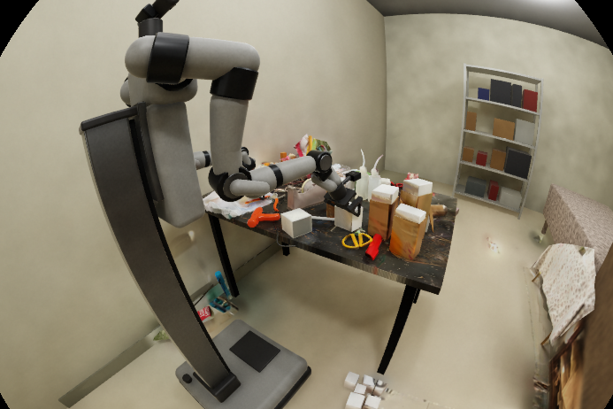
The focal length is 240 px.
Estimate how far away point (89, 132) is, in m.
0.293
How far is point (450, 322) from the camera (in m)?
1.227
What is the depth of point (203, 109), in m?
1.136
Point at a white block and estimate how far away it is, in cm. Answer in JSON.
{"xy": [291, 224], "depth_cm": 81.8}
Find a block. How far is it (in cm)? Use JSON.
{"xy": [402, 235], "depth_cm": 68.9}
